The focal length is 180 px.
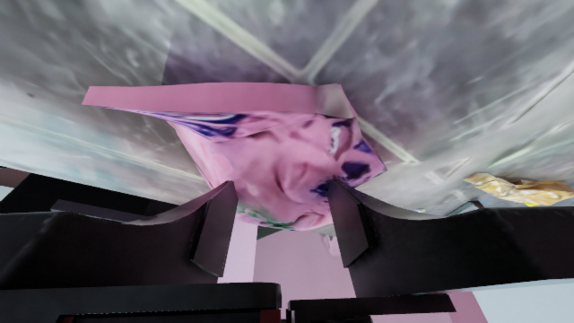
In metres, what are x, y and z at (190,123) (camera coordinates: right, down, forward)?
(-0.049, -0.020, 0.092)

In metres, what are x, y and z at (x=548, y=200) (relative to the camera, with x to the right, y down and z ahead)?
(0.290, 0.043, 0.198)

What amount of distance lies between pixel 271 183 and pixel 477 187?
237 mm

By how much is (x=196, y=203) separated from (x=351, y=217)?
82 mm

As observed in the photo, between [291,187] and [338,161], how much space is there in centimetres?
3.9

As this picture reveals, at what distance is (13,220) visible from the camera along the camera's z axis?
0.103 ft

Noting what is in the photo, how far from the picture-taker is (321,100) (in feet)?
0.348

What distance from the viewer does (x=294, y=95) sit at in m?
0.097

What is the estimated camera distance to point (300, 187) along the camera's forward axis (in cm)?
13.6

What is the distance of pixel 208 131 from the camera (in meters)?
0.104

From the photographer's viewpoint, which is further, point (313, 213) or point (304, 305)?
point (313, 213)

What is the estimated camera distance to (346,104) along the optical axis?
103 millimetres

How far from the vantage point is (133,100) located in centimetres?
6.2

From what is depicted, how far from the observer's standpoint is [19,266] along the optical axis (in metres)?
0.028

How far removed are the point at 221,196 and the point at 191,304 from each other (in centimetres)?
8.6

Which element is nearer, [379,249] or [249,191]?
[379,249]

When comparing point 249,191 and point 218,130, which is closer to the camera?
point 218,130
